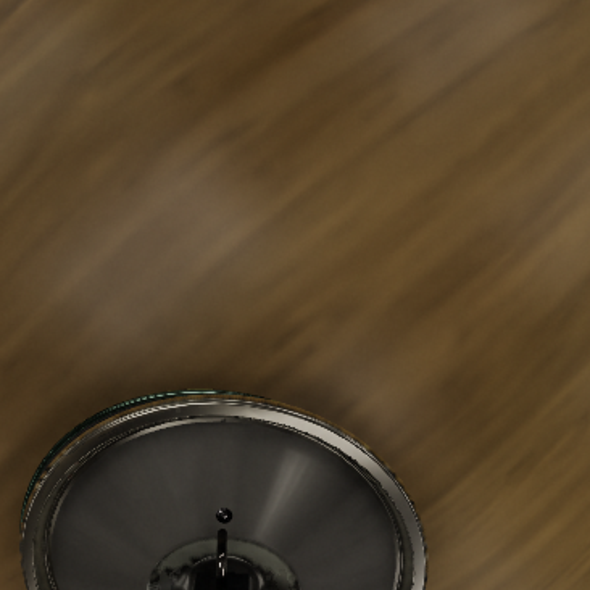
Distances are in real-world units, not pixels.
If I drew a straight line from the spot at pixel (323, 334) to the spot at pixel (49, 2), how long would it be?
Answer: 0.149 m
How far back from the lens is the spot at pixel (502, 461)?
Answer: 0.156 m
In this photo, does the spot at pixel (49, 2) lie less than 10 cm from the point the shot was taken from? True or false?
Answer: False
